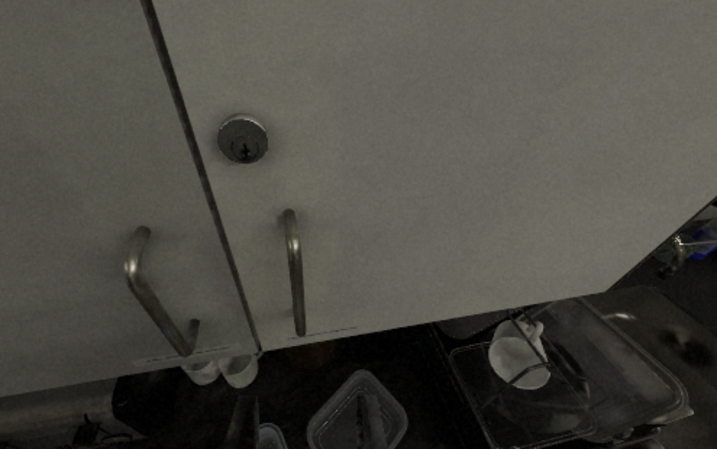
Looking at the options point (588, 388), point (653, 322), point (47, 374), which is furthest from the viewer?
point (653, 322)

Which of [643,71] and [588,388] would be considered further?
[588,388]

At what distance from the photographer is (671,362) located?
101.8 centimetres

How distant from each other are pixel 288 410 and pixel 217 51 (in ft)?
2.370

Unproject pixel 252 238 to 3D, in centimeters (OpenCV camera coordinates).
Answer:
(-6.9, 0.7, 16.2)

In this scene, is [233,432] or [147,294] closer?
[233,432]

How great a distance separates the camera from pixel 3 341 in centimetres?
16.1

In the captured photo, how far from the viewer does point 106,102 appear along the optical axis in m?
0.089

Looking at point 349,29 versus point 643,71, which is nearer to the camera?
point 349,29

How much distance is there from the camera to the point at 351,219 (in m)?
0.175

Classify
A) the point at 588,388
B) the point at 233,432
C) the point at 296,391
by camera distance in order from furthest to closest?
the point at 296,391 > the point at 588,388 > the point at 233,432

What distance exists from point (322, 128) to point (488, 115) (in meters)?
0.088

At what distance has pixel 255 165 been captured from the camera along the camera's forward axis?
12.8cm

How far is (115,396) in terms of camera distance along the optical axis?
435 mm

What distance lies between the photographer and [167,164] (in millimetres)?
113

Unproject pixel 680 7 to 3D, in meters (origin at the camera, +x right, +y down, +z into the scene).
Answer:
(0.141, -0.100, 0.140)

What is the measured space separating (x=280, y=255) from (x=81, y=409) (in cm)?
56.0

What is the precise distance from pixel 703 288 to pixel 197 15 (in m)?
1.465

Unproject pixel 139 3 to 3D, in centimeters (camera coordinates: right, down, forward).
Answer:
(-7.4, -7.5, 7.3)

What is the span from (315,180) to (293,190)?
13mm

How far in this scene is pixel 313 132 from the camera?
0.126 meters

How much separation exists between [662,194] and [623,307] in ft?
3.582

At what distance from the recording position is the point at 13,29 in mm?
66
